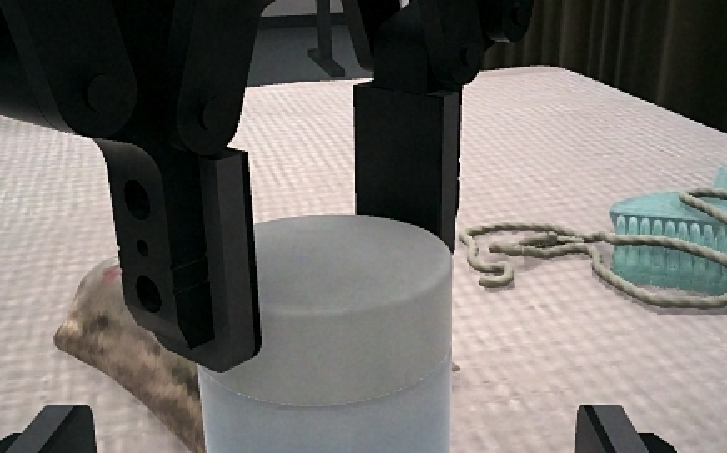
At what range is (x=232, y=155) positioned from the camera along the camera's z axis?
5.51 inches

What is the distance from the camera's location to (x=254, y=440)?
163mm

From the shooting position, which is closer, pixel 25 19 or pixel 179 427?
pixel 25 19

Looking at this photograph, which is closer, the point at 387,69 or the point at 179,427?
the point at 387,69

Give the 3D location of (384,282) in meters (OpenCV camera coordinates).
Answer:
(0.004, 0.010, 0.162)

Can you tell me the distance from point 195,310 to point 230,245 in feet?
0.040

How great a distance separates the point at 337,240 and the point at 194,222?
4.5cm

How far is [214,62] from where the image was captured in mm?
132

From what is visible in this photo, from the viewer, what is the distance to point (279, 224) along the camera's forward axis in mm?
192

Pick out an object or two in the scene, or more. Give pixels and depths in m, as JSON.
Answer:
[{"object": "pale round jar", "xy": [277, 445], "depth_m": 0.161}]

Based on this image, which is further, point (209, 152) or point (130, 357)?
point (130, 357)

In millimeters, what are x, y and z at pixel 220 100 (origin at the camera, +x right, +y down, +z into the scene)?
(-20, -18, 132)

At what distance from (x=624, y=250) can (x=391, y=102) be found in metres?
0.283

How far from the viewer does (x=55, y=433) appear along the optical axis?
0.479ft

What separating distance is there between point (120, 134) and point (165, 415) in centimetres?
21.0

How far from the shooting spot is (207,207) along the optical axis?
14.2cm

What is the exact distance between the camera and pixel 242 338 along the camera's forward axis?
150 millimetres

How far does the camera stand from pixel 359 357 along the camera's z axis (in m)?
0.155
